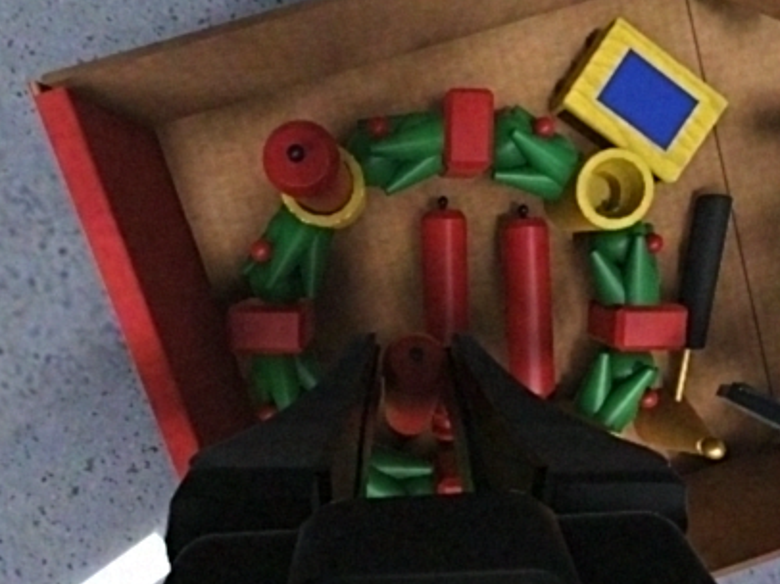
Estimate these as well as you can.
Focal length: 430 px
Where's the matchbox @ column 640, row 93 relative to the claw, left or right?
Right
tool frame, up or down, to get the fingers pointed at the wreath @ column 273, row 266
Up
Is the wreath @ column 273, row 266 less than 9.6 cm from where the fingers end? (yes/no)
Yes
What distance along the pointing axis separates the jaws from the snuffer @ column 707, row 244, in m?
0.038 m
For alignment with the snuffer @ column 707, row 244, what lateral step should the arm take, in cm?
Right: 10.5 cm
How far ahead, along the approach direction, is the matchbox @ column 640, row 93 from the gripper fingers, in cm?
4.7 cm
